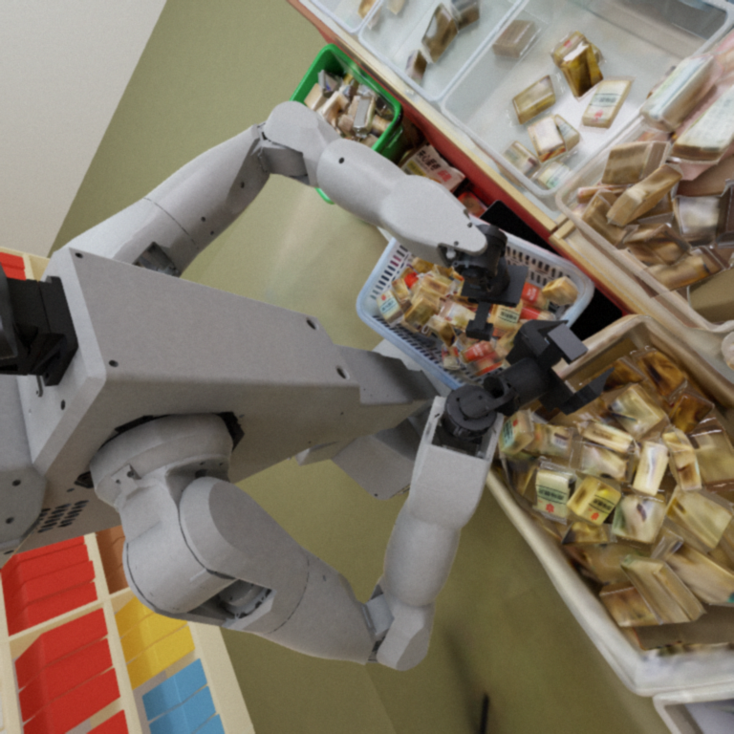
How far is the surface at (484, 346) beyond the yellow snack at (596, 494) as seen from the camera? Give it in inches. Just the number.
10.6
I'd like the distance from the camera to the snack packet at (364, 100). Give it in inches. Just the number.
37.1
The wrapped toast pack at (637, 204) is how far from the camera? Give it in inches. Just the number.
17.8
The wrapped snack pack at (644, 247): more than 40 inches from the lens or not? Return a boolean.
false
Checking: how far is the surface at (723, 90) from my camera right now? Give it in inches. Just the number.
17.7
Say which is nearer to the lens: the surface at (120, 359) or the surface at (367, 314).
surface at (120, 359)
the depth at the surface at (333, 171)? Give it in inches. Just the number.
23.4
